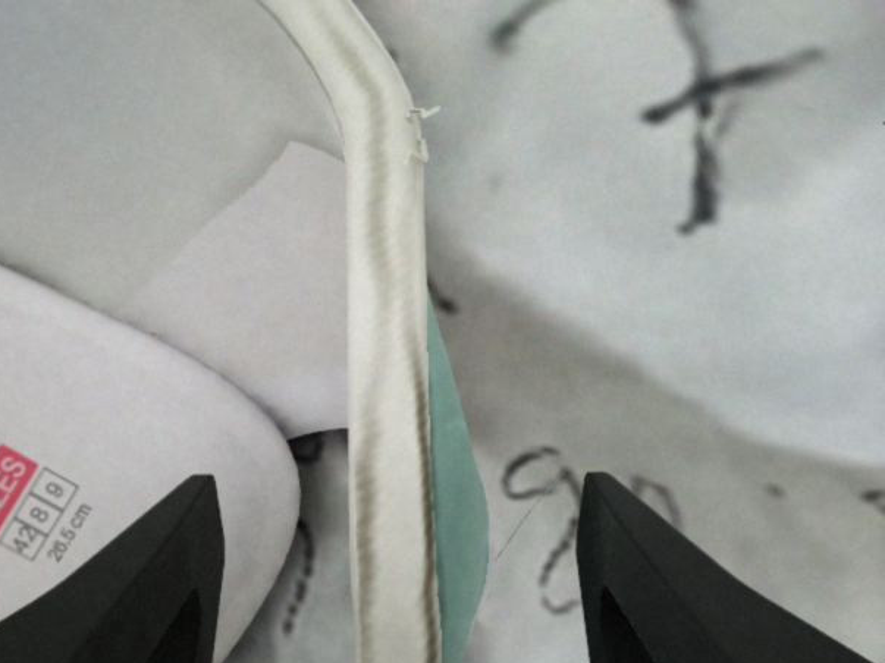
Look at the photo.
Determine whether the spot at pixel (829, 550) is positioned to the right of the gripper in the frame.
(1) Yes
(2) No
(1)
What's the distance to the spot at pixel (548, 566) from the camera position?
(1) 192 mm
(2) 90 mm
(1)
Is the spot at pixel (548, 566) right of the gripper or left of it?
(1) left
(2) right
(2)
